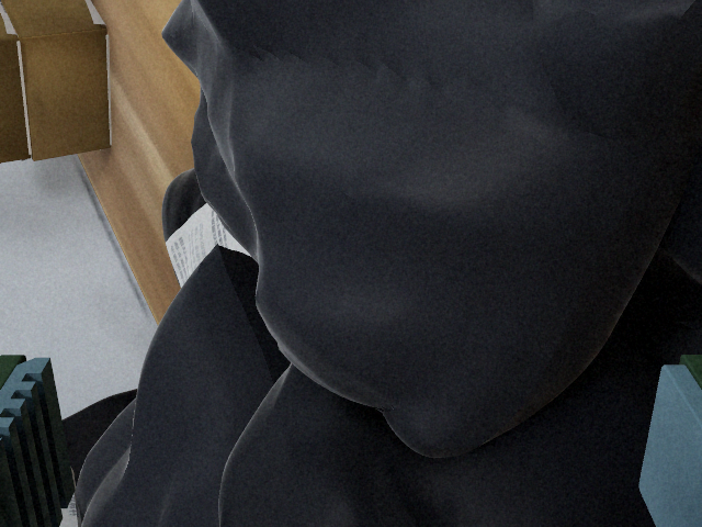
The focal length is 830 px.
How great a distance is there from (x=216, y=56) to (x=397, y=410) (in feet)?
0.34

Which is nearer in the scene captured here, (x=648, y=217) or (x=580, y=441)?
(x=648, y=217)

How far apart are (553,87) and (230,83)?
90 mm

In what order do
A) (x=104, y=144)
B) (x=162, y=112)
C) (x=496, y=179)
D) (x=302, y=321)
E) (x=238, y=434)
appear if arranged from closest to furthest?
(x=496, y=179)
(x=302, y=321)
(x=238, y=434)
(x=162, y=112)
(x=104, y=144)

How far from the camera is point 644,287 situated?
0.24 metres

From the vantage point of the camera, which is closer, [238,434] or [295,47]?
[295,47]

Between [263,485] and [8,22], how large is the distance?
2.053 feet

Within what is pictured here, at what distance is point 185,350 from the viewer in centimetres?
28.8

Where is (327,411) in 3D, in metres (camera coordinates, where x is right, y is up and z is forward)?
(-0.006, -0.036, 0.203)

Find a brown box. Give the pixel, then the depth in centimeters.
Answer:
(65,82), 74.4 centimeters

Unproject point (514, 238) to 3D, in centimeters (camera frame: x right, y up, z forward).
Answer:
(3.0, 0.5, 15.2)

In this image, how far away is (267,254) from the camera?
0.18 meters

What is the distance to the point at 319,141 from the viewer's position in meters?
0.17

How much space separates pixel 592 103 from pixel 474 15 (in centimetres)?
3.1

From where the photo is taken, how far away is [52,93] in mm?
745

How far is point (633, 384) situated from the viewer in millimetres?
200

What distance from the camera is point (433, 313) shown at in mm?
163

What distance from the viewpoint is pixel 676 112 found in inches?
5.56
